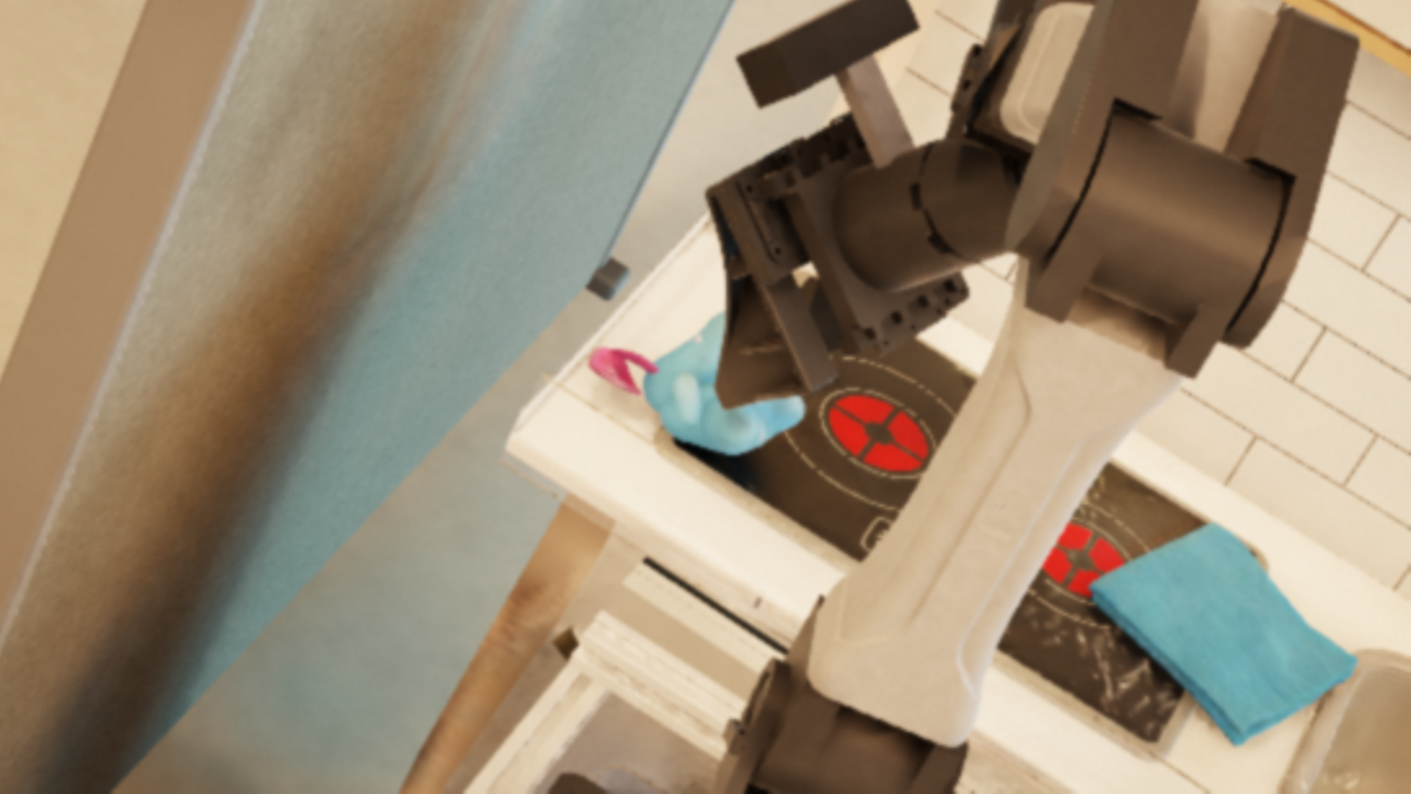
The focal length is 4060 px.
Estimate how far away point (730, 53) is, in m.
3.209
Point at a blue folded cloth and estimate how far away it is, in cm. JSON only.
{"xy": [1195, 609], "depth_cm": 195.0}
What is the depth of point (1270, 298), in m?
1.402
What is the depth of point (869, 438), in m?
1.970
